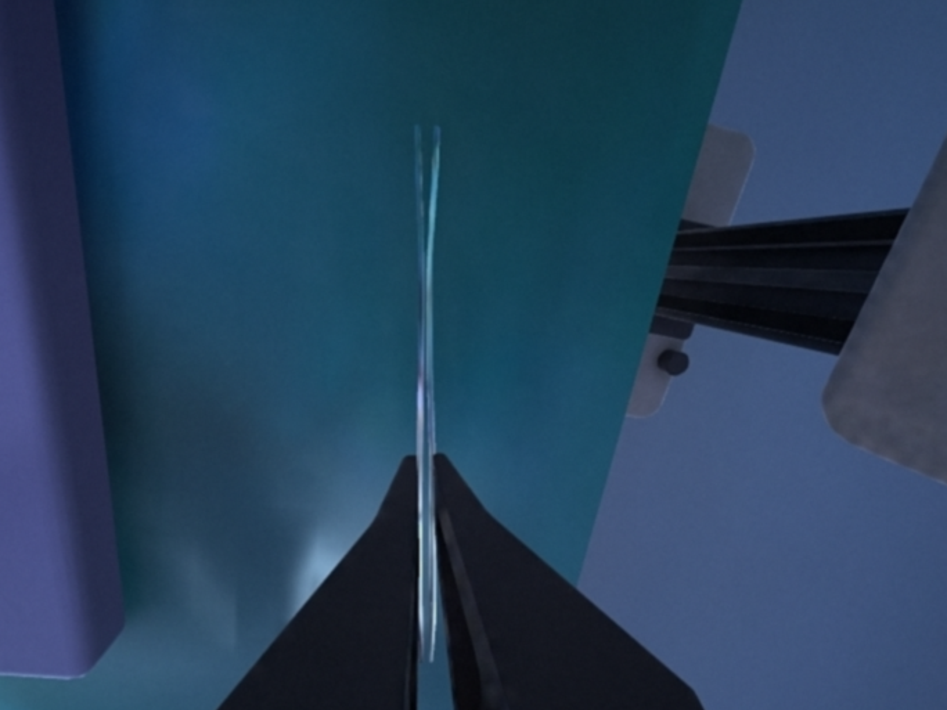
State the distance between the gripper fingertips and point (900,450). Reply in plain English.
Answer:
Measured from the fingertips, point (900,450) is 17.7 centimeters away.
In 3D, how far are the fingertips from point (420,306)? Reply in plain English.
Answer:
From the fingertips, the distance to point (420,306) comes to 4.4 centimeters.
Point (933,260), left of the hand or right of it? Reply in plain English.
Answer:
In the photo, point (933,260) is found to the right of the gripper.
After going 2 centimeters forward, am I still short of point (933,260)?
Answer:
yes
